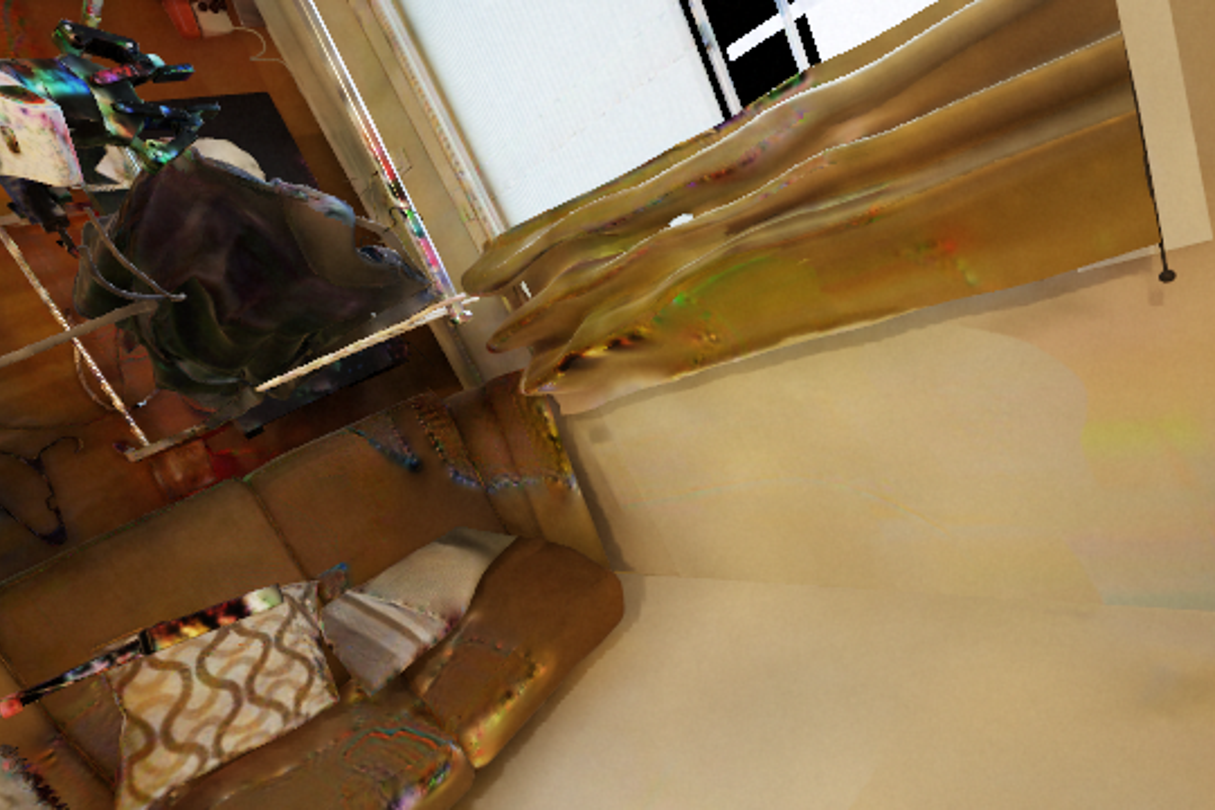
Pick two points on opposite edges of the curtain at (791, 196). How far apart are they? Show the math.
Real size ≈ 157.1 cm
Edges: (465, 290), (1133, 99)
Apparent size = √((1133 - 465)² + (290 - 99)²) = 695 px
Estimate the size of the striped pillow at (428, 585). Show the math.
Real size ≈ 57.0 cm
Edges: (339, 659), (492, 533)
Apparent size = √((492 - 339)² + (659 - 533)²) = 198 px
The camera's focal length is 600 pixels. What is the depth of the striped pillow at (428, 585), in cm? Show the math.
Depth = focal length · real size / apparent size = 600 · 57.0 / 198 = 172.7 cm
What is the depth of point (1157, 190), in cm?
105.1
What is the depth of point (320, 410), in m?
2.22
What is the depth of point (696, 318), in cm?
148.6
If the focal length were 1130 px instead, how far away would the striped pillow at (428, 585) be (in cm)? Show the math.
Depth = focal length · real size / apparent size = 1130 · 57.0 / 198 = 325.3 cm
